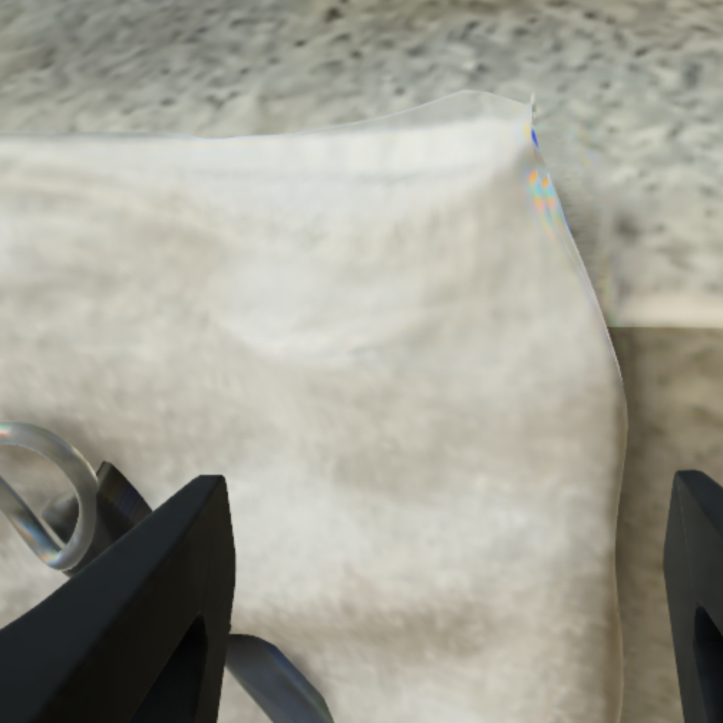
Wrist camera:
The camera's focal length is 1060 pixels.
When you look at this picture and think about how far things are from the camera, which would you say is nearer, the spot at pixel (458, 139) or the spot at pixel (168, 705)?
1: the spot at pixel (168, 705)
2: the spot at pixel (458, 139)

1: the spot at pixel (168, 705)

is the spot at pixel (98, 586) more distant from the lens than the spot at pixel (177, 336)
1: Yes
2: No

2: No

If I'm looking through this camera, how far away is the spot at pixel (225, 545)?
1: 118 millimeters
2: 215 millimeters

1: 118 millimeters

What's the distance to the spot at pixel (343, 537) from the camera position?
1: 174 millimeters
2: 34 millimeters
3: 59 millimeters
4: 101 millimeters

1: 174 millimeters

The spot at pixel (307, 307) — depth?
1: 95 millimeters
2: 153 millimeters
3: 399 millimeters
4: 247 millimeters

2: 153 millimeters

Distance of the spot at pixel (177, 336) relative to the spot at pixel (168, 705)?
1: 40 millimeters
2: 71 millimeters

2: 71 millimeters

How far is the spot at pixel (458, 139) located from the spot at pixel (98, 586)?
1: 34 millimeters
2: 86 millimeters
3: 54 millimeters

2: 86 millimeters

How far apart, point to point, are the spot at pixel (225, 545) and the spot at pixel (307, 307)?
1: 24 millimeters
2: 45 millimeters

2: 45 millimeters

